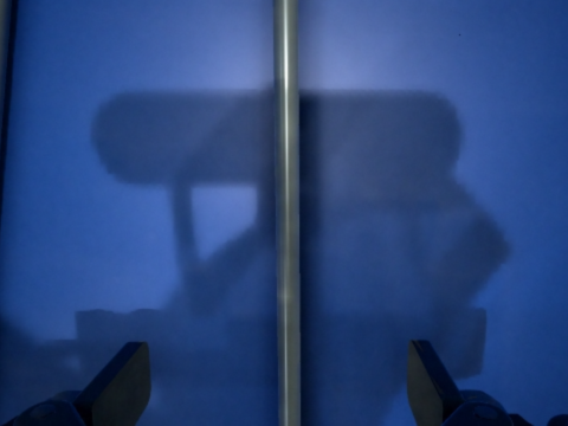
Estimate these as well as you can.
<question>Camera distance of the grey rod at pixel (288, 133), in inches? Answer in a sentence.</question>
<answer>The grey rod at pixel (288, 133) lies at roughly 5.9in from the camera.</answer>
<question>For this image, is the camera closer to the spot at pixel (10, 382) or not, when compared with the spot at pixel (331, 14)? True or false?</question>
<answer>false</answer>
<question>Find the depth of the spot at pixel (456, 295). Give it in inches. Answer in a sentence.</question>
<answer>The spot at pixel (456, 295) appears at a camera distance of 6.5in.</answer>
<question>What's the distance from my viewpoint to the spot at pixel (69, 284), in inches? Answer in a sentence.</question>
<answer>From the lens, the spot at pixel (69, 284) is about 6.8in away.</answer>
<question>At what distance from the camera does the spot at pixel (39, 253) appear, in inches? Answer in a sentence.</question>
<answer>The estimated depth of the spot at pixel (39, 253) from the camera is 6.8in.</answer>
